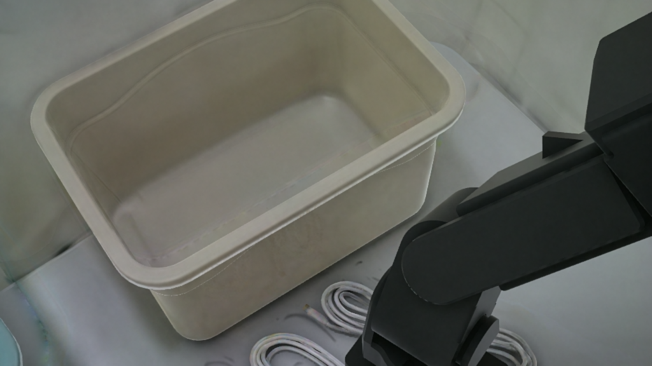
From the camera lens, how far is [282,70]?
3.175 ft

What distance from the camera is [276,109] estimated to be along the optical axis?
1001mm

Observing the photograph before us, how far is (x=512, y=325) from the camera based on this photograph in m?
0.876

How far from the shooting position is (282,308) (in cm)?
89.6

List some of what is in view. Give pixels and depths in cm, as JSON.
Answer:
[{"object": "beige plastic bin", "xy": [269, 185], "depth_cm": 96.4}, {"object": "white cable hank", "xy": [255, 356], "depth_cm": 85.5}]

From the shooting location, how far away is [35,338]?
2.929ft

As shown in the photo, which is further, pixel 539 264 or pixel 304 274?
pixel 304 274

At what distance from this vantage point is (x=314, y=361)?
862mm

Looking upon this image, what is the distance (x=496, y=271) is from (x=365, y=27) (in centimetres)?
39.7

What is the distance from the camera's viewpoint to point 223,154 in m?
0.986

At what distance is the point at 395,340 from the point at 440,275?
0.074 meters

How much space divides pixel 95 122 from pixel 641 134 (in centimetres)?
53.4

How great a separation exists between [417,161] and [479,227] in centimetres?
29.8

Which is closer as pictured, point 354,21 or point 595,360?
point 595,360

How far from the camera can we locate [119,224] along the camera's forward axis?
947 millimetres

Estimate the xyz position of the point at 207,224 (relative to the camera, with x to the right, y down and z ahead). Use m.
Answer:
(-0.111, 0.039, 0.944)

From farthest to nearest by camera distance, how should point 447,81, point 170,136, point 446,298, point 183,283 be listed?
point 170,136 > point 447,81 > point 183,283 > point 446,298

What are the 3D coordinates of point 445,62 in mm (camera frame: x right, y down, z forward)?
(98, -99, 827)
